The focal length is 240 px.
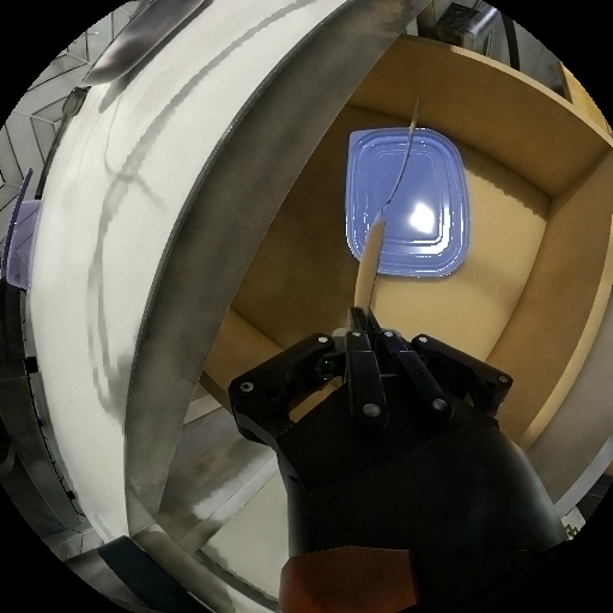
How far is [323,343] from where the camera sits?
0.380 ft

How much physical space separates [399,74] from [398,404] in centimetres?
25.7

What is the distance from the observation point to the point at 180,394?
7.3 centimetres

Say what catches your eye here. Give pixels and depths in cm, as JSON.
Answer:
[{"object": "spatula", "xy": [378, 231], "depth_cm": 13.7}]

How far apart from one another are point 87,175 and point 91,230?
50 millimetres

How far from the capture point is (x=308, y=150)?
0.060m

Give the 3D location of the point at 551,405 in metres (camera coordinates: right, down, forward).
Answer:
(0.130, 0.052, 0.074)

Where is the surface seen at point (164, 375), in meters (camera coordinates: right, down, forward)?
(-0.041, 0.020, 0.061)

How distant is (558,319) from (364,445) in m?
0.150

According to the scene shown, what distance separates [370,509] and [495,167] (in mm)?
289

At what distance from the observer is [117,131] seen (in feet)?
0.207

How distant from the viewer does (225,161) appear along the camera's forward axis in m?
0.042

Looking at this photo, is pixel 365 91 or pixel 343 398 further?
pixel 365 91

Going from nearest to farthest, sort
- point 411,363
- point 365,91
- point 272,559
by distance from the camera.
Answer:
point 411,363 → point 272,559 → point 365,91

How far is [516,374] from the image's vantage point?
119 mm

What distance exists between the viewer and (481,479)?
0.089ft

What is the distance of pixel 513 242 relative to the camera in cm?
16.7

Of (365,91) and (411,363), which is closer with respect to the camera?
(411,363)
